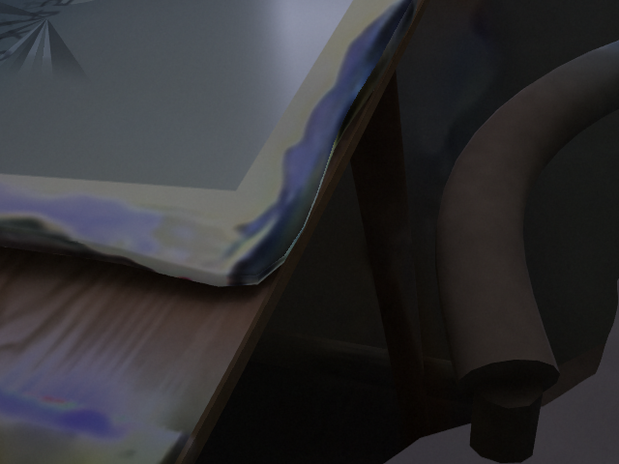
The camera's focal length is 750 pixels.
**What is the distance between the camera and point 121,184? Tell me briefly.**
Estimated at 34.8 cm.

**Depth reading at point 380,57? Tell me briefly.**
Approximately 42.0 cm.

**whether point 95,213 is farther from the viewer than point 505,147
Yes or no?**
no

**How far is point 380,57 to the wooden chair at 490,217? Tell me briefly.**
Approximately 10.8 cm.

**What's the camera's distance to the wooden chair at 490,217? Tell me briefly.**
40.0 cm, roughly.

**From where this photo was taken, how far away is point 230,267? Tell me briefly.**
Depth: 30.4 cm.

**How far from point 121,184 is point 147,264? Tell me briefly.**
Around 5.5 cm, point to point.

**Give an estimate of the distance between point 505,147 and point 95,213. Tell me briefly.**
Approximately 23.8 cm.

